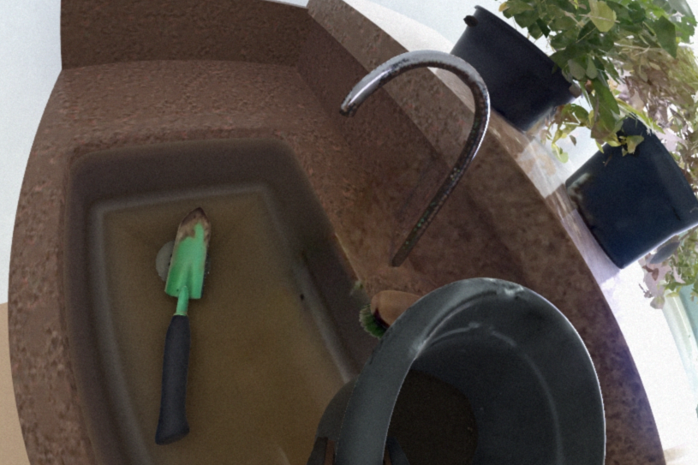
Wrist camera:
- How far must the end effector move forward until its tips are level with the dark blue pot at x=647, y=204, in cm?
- 11.1 cm
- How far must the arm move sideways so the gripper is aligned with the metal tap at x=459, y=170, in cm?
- Right: 11.6 cm
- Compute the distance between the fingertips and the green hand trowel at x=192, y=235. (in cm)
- 41.4 cm
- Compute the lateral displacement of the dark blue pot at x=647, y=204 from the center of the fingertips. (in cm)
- Right: 32.9 cm
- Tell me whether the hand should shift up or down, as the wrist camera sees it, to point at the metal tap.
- Up
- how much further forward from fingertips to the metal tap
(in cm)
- 18.9 cm
